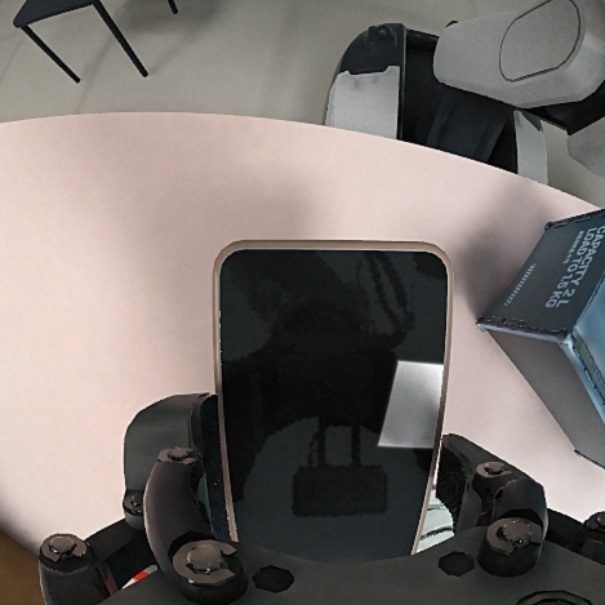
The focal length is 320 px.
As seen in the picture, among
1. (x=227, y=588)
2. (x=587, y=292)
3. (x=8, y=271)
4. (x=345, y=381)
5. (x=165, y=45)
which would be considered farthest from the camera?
(x=165, y=45)

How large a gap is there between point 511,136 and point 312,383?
815mm

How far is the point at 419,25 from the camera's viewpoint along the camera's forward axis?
0.906 metres

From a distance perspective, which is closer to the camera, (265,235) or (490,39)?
(265,235)

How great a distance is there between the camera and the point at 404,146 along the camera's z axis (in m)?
0.202

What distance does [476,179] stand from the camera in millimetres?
203

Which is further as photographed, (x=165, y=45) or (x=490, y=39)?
(x=165, y=45)

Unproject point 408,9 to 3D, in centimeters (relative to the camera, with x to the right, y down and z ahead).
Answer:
(44.5, -121.7, 90.0)

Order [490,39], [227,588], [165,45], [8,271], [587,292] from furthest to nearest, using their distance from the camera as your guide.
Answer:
[165,45] > [490,39] > [8,271] > [587,292] > [227,588]

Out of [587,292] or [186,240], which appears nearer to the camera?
[587,292]

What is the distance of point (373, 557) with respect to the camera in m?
0.107

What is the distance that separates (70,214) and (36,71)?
165.0 cm

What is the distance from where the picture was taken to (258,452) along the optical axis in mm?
104

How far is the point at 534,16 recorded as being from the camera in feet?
0.586

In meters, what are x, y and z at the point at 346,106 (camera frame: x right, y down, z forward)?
(0.094, -0.420, 0.600)

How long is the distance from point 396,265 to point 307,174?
0.130 m

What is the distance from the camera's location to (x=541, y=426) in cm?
21.5

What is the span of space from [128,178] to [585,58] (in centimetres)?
39.3

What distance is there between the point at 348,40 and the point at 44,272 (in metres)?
1.242

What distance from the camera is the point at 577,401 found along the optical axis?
0.153 m

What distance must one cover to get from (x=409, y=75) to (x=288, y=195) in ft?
2.624

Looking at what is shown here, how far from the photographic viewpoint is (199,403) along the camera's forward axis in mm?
82

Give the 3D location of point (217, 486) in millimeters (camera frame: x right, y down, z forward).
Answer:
(-27, 59, 89)
